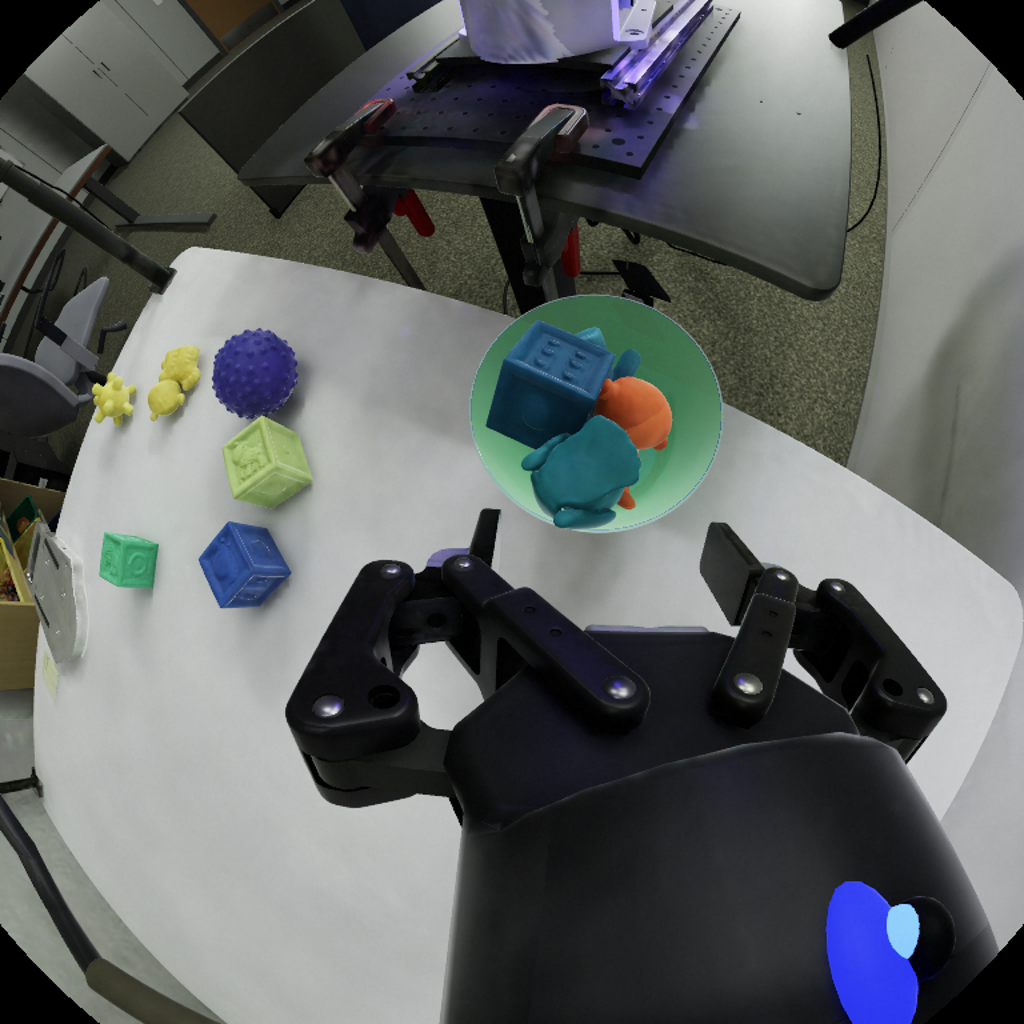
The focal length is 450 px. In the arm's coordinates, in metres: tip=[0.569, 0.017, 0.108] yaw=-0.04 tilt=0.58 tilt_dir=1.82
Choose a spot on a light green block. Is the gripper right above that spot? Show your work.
Light green block: at (266, 463)
Spot straight below the gripper: (602, 550)
Offset right in the picture ~ -0.265 m
Offset up in the picture ~ 0.051 m
Picture right, in the arm's axes = (cos(yaw), sin(yaw)) = (cos(-0.04), sin(-0.04)) = (0.999, -0.040)
Picture up, in the arm's axes = (-sin(yaw), cos(yaw)) = (0.040, 0.999)
Move = offset right * picture right + offset up * picture up = -0.265 * (0.999, -0.040) + 0.051 * (0.040, 0.999) = (-0.263, 0.062) m
Goal = tip + move = (0.569, 0.017) + (-0.263, 0.062) = (0.306, 0.079) m
Length of the move = sqrt((-0.263)**2 + 0.062**2) = 0.270 m
Lined up (within 0.02 m)? 0.270 >= 0.02, so no
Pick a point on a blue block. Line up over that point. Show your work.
Blue block: at (551, 400)
Spot straight below the gripper: (602, 550)
Offset right in the picture ~ -0.030 m
Offset up in the picture ~ 0.075 m
Picture right, in the arm's axes = (cos(yaw), sin(yaw)) = (cos(-0.04), sin(-0.04)) = (0.999, -0.040)
Picture up, in the arm's axes = (-sin(yaw), cos(yaw)) = (0.040, 0.999)
Move = offset right * picture right + offset up * picture up = -0.030 * (0.999, -0.040) + 0.075 * (0.040, 0.999) = (-0.027, 0.076) m
Goal = tip + move = (0.569, 0.017) + (-0.027, 0.076) = (0.542, 0.093) m
Length of the move = sqrt((-0.027)**2 + 0.076**2) = 0.081 m
Lined up already (within 0.02 m)? 0.081 >= 0.02, so no
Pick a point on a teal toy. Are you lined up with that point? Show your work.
Teal toy: at (591, 464)
Spot straight below the gripper: (602, 550)
Offset right in the picture ~ -0.007 m
Offset up in the picture ~ 0.037 m
Picture right, in the arm's axes = (cos(yaw), sin(yaw)) = (cos(-0.04), sin(-0.04)) = (0.999, -0.040)
Picture up, in the arm's axes = (-sin(yaw), cos(yaw)) = (0.040, 0.999)
Move = offset right * picture right + offset up * picture up = -0.007 * (0.999, -0.040) + 0.037 * (0.040, 0.999) = (-0.006, 0.037) m
Goal = tip + move = (0.569, 0.017) + (-0.006, 0.037) = (0.563, 0.054) m
Length of the move = sqrt((-0.006)**2 + 0.037**2) = 0.037 m
Lined up (within 0.02 m)? 0.037 >= 0.02, so no
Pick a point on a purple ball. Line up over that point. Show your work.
Purple ball: at (256, 372)
Spot straight below the gripper: (602, 550)
Offset right in the picture ~ -0.283 m
Offset up in the picture ~ 0.129 m
Picture right, in the arm's axes = (cos(yaw), sin(yaw)) = (cos(-0.04), sin(-0.04)) = (0.999, -0.040)
Picture up, in the arm's axes = (-sin(yaw), cos(yaw)) = (0.040, 0.999)
Move = offset right * picture right + offset up * picture up = -0.283 * (0.999, -0.040) + 0.129 * (0.040, 0.999) = (-0.278, 0.140) m
Goal = tip + move = (0.569, 0.017) + (-0.278, 0.140) = (0.291, 0.157) m
Length of the move = sqrt((-0.278)**2 + 0.140**2) = 0.311 m
Lined up already (within 0.02 m)? 0.311 >= 0.02, so no
